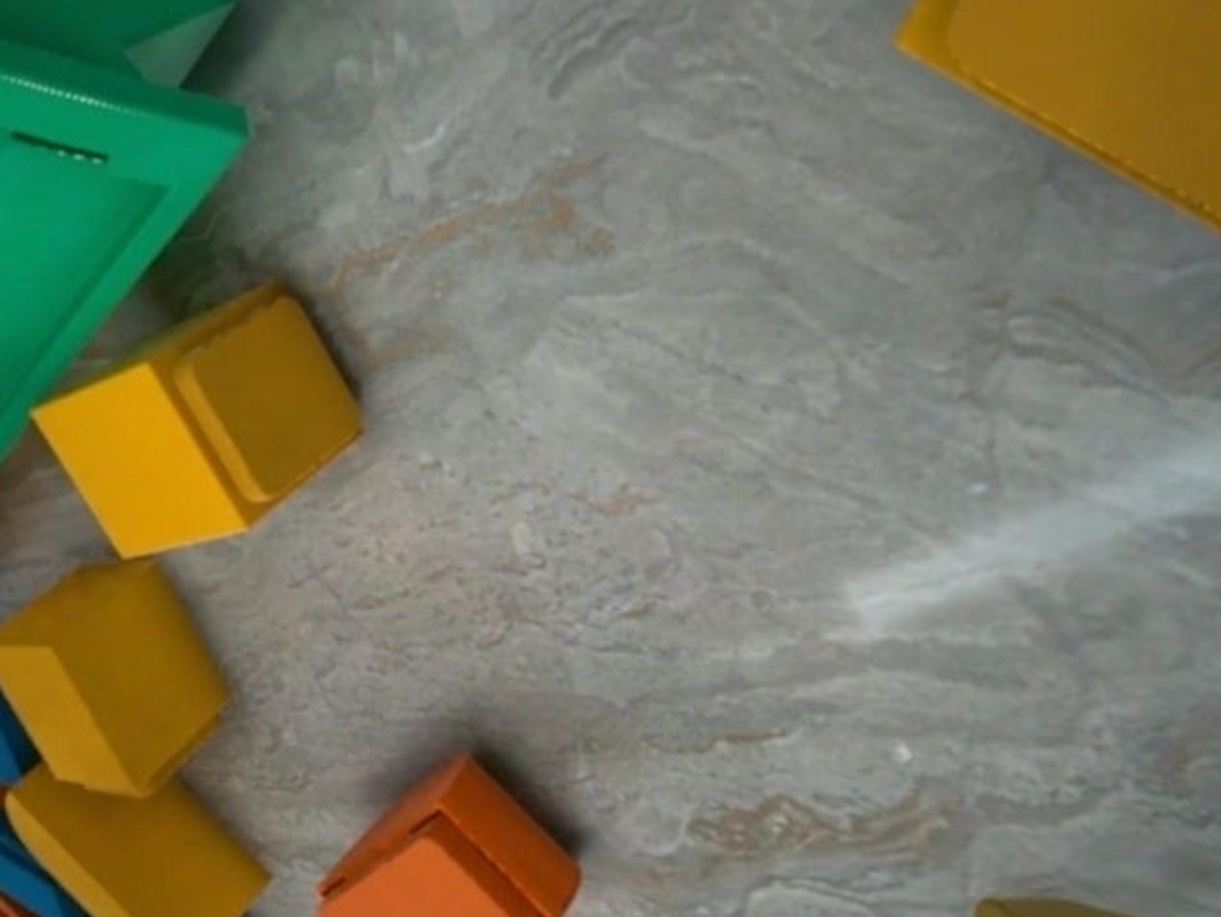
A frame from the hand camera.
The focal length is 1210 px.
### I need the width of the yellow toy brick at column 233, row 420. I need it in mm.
51 mm

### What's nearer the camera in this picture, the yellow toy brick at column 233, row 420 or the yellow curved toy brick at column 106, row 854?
the yellow toy brick

